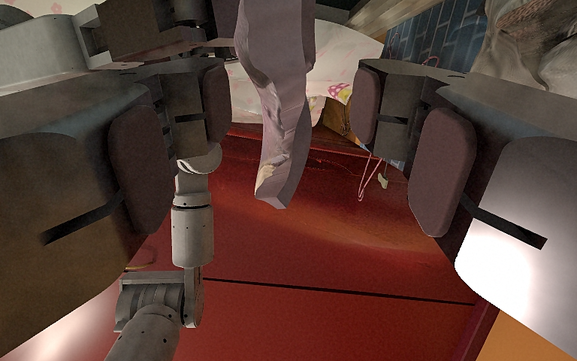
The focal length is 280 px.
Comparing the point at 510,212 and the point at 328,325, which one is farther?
the point at 328,325

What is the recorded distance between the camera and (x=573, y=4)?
0.187 metres

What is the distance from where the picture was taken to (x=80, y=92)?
6.5 cm

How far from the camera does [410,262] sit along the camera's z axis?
1112 millimetres

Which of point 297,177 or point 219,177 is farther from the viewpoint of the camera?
point 219,177

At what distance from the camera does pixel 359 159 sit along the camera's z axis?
3.171ft

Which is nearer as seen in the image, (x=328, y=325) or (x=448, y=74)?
(x=448, y=74)

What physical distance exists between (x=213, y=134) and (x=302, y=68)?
0.059m

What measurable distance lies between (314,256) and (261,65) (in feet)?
3.305

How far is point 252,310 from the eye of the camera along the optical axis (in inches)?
44.08

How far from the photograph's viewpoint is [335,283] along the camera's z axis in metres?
1.120

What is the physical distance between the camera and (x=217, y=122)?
0.389 feet

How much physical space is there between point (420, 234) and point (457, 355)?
0.662m

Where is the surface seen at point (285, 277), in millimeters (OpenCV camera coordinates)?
(-13, 382, 1091)

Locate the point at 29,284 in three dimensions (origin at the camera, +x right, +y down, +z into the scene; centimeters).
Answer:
(-4.5, 1.8, 4.8)

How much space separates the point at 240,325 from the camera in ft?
3.730

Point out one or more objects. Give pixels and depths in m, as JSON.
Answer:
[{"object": "mauve crumpled cloth", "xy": [288, 24], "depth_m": 0.138}]

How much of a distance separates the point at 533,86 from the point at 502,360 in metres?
1.391
